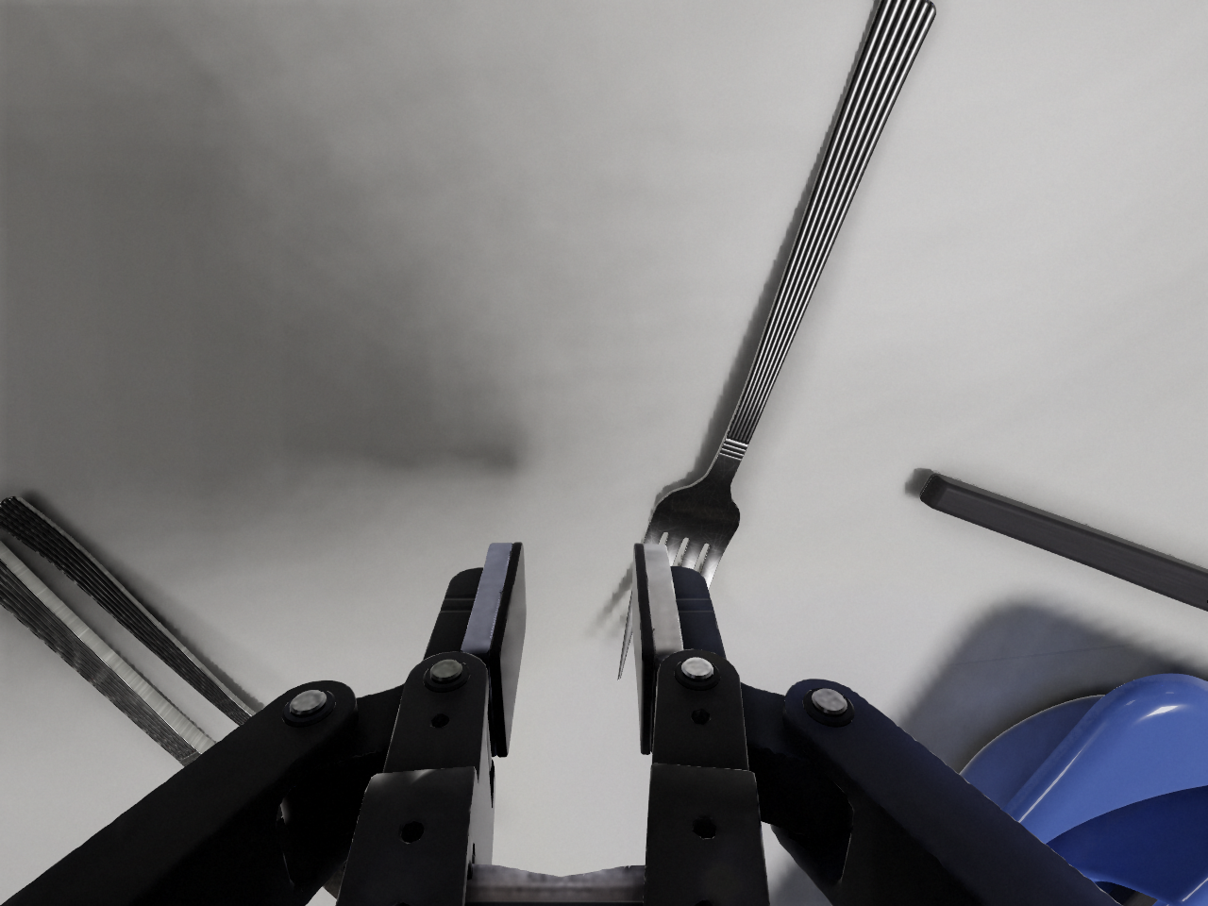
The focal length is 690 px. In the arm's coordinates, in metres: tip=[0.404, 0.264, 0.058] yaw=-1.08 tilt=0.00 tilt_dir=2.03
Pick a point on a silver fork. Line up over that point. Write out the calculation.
Silver fork: at (894, 47)
Where the gripper would land: (588, 462)
Error right in the picture ≈ 0.074 m
Error up in the picture ≈ 0.108 m
Picture right, in the arm's axes = (cos(yaw), sin(yaw)) = (cos(-1.08), sin(-1.08)) = (0.471, -0.882)
Picture up, in the arm's axes = (-sin(yaw), cos(yaw)) = (0.882, 0.471)
Move = error right × picture right + error up × picture up = 0.074 × (0.471, -0.882) + 0.108 × (0.882, 0.471) = (0.130, -0.014) m
Goal = tip + move = (0.404, 0.264) + (0.130, -0.014) = (0.534, 0.250) m
Distance to move = √(0.130² + (-0.014)²) = 0.131 m
Lined up already (within 0.02 m)? 0.131 ≥ 0.02, so no
